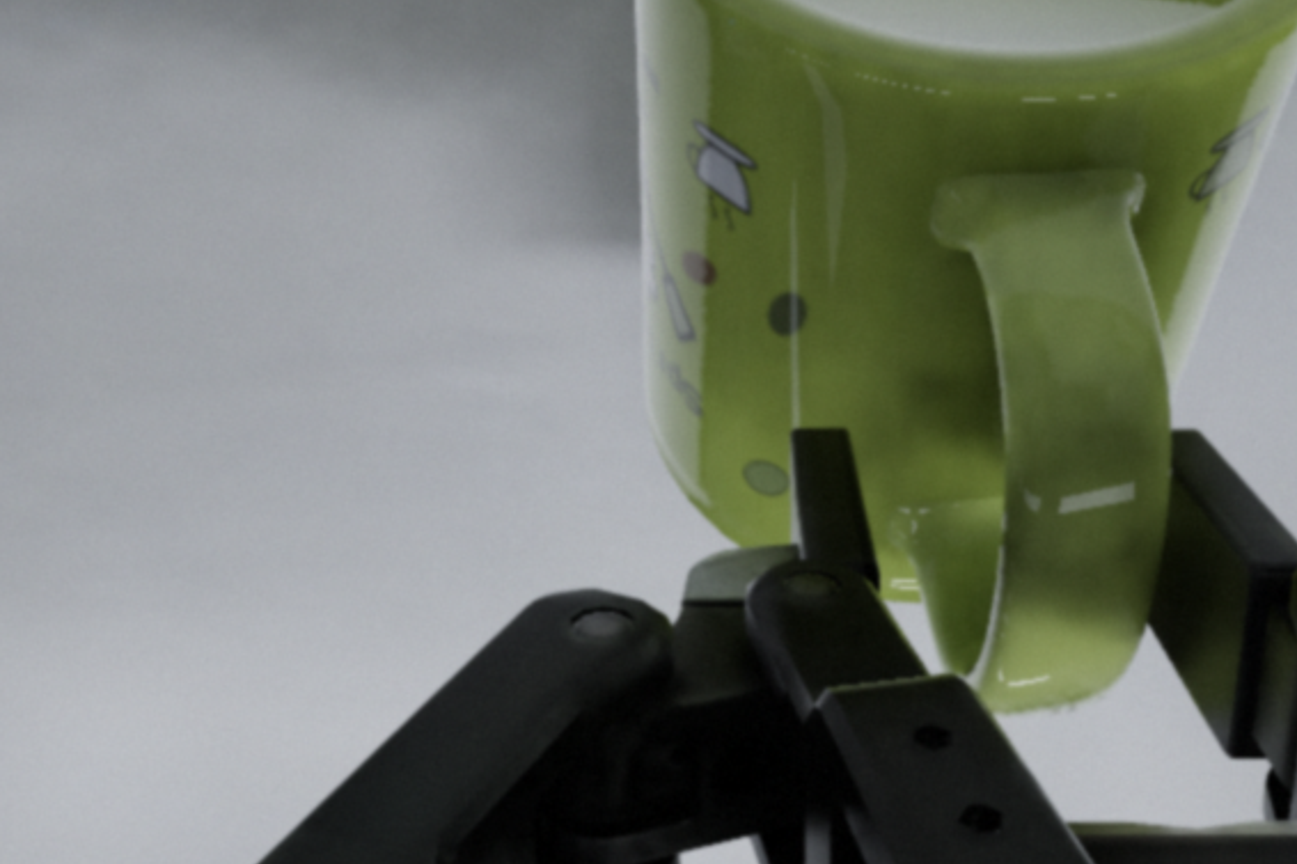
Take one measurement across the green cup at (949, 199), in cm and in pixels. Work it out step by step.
True size ≈ 7.5 cm
Opposite edges: (639, 109), (1216, 277)
Size in pixels = √((1216 - 639)² + (277 - 109)²) = 601 px
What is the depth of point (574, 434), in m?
0.32
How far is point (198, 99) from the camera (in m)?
0.25
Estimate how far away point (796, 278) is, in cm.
16.9
